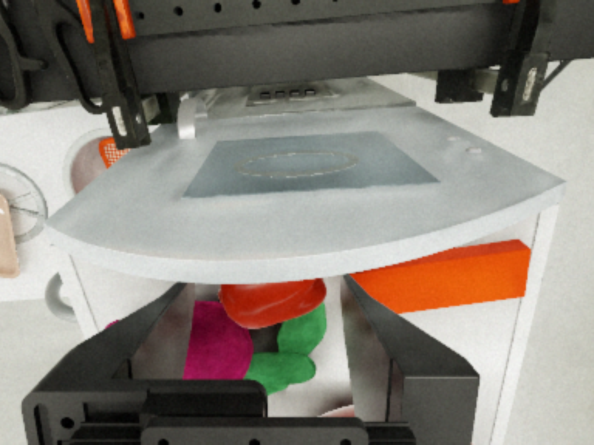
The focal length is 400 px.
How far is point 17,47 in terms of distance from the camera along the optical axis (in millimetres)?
263

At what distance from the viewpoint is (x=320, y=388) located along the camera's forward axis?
0.247 meters

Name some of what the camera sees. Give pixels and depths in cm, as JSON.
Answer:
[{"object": "white panel", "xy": [218, 173], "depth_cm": 22.8}, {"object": "scissors", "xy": [2, 23], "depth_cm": 25.5}]

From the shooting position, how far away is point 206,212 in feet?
0.595

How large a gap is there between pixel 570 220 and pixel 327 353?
1191 mm

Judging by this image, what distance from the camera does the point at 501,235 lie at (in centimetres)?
20.5

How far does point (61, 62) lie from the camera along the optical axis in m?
0.267

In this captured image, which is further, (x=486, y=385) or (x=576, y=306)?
(x=576, y=306)

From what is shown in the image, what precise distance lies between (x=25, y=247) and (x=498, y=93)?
666 millimetres

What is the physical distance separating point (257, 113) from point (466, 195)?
0.262 meters

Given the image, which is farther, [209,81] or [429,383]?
[209,81]

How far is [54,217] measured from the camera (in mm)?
184

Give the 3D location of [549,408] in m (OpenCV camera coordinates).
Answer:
(0.927, 0.686, 1.498)

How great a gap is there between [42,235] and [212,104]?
356 mm

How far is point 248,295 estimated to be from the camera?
6.71 inches

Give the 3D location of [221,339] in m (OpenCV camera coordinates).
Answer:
(-0.036, 0.056, 0.189)

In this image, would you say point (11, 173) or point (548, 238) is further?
point (11, 173)

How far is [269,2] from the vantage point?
0.255 meters
